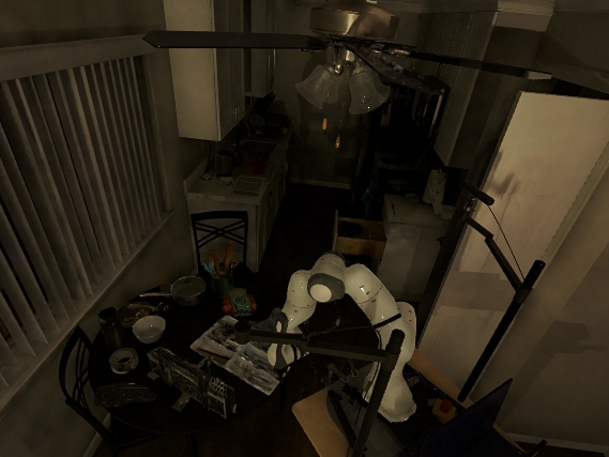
**depth of the ceiling fan blades at <282, 41>
[m] Format: JSON**
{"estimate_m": 1.16}

**Report the depth value at the white cutlery tray at <209, 343>. [m] Format: JSON**
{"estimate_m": 1.82}

**How much distance lies between point <310, 47> and point <480, 454>, point to point in m? Format: JSON**
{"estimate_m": 1.42}

**What depth does the camera see the chair at <125, 431> at in m? Format: JSON**
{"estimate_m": 1.65}

